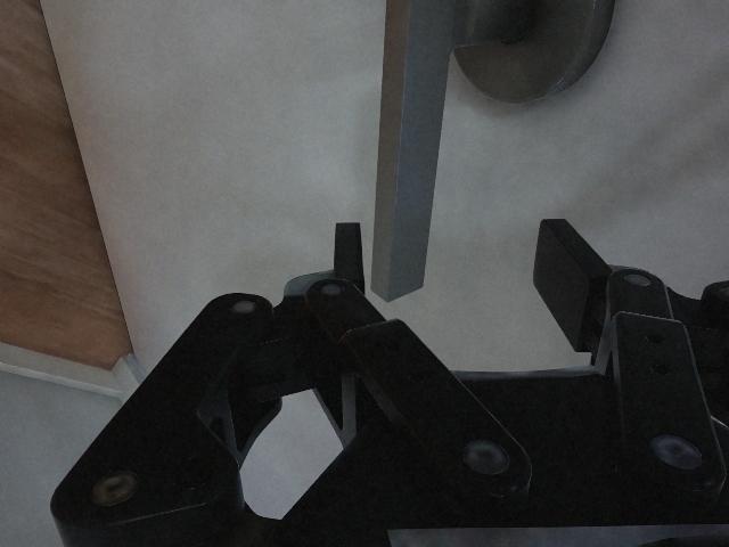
Camera distance of pixel (x=235, y=450), in centimeters? Round it. Format: JSON
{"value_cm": 11}
how much further is pixel (x=279, y=361) than pixel (x=196, y=382) from the cam
In centimeters, please. Round it. Format: JSON
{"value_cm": 3}
What's the z-distance of pixel (x=499, y=206) from the camera, in centimeters? Round it. Format: JSON
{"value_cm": 25}
Which is nearer to us in this shot, pixel (x=211, y=157) or pixel (x=396, y=535)? Format: JSON
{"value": "pixel (x=396, y=535)"}
How far would I have to move to get from pixel (x=211, y=157) to pixel (x=196, y=382) in a straight line, in centimeters? Round it. Format: JSON
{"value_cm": 44}
